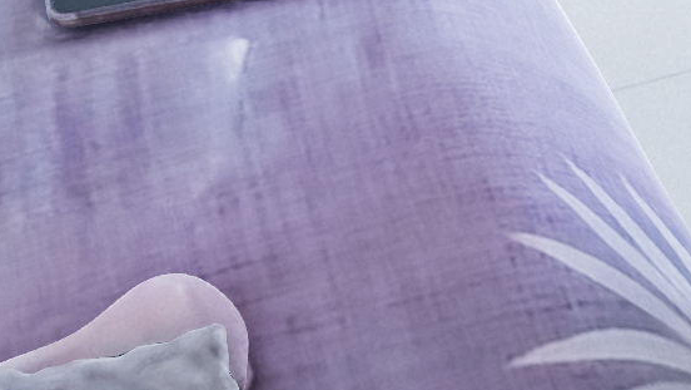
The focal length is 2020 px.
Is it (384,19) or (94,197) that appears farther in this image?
(384,19)

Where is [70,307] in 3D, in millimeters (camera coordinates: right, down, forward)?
(-94, 38, 687)

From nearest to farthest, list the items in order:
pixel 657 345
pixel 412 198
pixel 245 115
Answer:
pixel 657 345 → pixel 412 198 → pixel 245 115

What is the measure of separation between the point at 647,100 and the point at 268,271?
30.09 inches

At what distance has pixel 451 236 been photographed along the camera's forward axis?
681 millimetres

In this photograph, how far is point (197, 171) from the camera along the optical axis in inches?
28.66

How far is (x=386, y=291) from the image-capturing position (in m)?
0.666

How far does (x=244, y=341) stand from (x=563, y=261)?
111 millimetres

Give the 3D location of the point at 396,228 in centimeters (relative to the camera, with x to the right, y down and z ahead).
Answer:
(1.7, 1.2, 68.8)

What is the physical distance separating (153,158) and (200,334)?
0.412 ft

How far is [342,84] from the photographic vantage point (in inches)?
29.59

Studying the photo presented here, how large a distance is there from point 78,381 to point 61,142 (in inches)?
5.94

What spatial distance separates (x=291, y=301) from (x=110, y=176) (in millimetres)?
102

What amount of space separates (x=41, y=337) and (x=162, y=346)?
0.066m

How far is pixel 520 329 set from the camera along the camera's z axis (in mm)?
645

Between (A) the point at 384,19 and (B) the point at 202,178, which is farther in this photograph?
(A) the point at 384,19

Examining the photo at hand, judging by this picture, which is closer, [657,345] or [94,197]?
[657,345]

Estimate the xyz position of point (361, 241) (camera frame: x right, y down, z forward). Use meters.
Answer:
(0.005, 0.016, 0.686)

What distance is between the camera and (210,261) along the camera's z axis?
69.1cm

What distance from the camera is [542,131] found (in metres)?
0.734

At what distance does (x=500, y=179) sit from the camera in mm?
702

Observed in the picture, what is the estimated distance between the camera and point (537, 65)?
0.780 metres

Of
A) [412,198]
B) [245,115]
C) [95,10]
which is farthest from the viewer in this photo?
[95,10]
